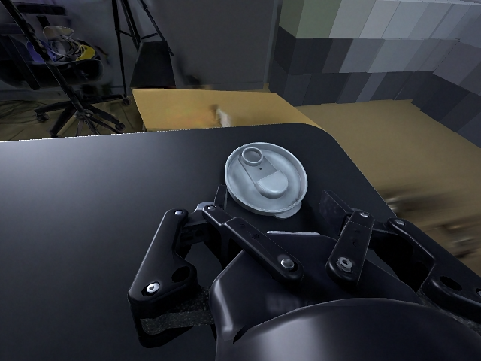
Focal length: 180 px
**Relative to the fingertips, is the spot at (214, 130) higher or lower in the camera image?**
The spot at (214, 130) is higher in the camera image.

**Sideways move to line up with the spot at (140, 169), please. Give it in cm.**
To line the gripper up with the spot at (140, 169), it needs to move 14.3 cm to the left.

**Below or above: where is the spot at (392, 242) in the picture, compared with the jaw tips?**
The spot at (392, 242) appears below the jaw tips in the picture.

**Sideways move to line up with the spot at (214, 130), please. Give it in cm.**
To line the gripper up with the spot at (214, 130), it needs to move 6.6 cm to the left.

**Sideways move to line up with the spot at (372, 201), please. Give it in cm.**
To line the gripper up with the spot at (372, 201), it needs to move 11.1 cm to the right.

